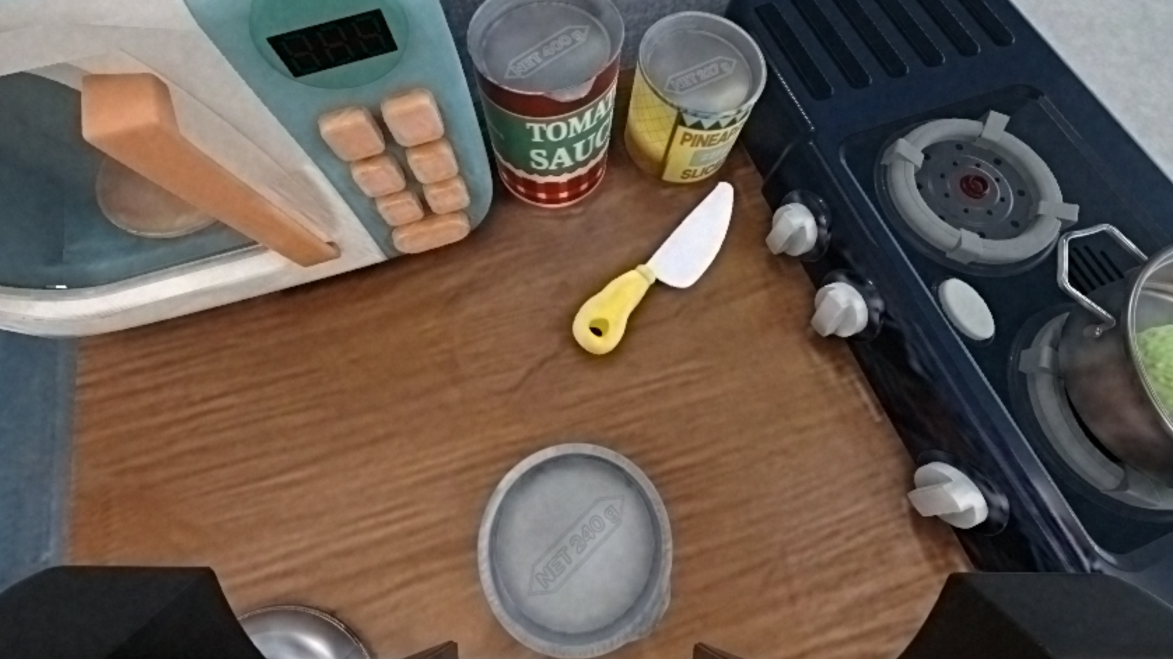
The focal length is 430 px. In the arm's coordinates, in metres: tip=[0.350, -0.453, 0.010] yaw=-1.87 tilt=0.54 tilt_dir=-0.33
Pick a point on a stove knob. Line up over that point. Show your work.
Stove knob: at (952, 491)
Spot straight below the gripper: (575, 650)
Offset right in the image: about 0.157 m
Offset up in the image: about 0.047 m
Image right, in the arm's axes = (cos(yaw), sin(yaw)) = (cos(-1.87), sin(-1.87)) = (-0.295, -0.956)
Image up, in the arm's axes = (-sin(yaw), cos(yaw)) = (0.956, -0.295)
Move = offset right * image right + offset up * image up = 0.157 * (-0.295, -0.956) + 0.047 * (0.956, -0.295) = (-0.001, -0.164) m
New position = tip + move = (0.350, -0.453) + (-0.001, -0.164) = (0.349, -0.617) m
Length of the move = sqrt((-0.001)^2 + (-0.164)^2) = 0.164 m
Lined up to begin with (within 0.02 m)? 0.164 >= 0.02, so no
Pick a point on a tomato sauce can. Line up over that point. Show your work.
Tomato sauce can: at (536, 168)
Spot straight below the gripper: (575, 650)
Offset right in the image: about -0.021 m
Offset up in the image: about 0.198 m
Image right, in the arm's axes = (cos(yaw), sin(yaw)) = (cos(-1.87), sin(-1.87)) = (-0.295, -0.956)
Image up, in the arm's axes = (-sin(yaw), cos(yaw)) = (0.956, -0.295)
Move = offset right * image right + offset up * image up = -0.021 * (-0.295, -0.956) + 0.198 * (0.956, -0.295) = (0.195, -0.038) m
New position = tip + move = (0.350, -0.453) + (0.195, -0.038) = (0.545, -0.491) m
Length of the move = sqrt(0.195^2 + (-0.038)^2) = 0.199 m
Lined up to begin with (within 0.02 m)? 0.199 >= 0.02, so no
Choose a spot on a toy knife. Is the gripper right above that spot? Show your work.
Toy knife: at (697, 239)
Spot straight below the gripper: (575, 650)
Offset right in the image: about 0.068 m
Offset up in the image: about 0.177 m
Image right, in the arm's axes = (cos(yaw), sin(yaw)) = (cos(-1.87), sin(-1.87)) = (-0.295, -0.956)
Image up, in the arm's axes = (-sin(yaw), cos(yaw)) = (0.956, -0.295)
Move = offset right * image right + offset up * image up = 0.068 * (-0.295, -0.956) + 0.177 * (0.956, -0.295) = (0.149, -0.117) m
New position = tip + move = (0.350, -0.453) + (0.149, -0.117) = (0.499, -0.570) m
Length of the move = sqrt(0.149^2 + (-0.117)^2) = 0.189 m
Lined up (within 0.02 m)? 0.189 >= 0.02, so no
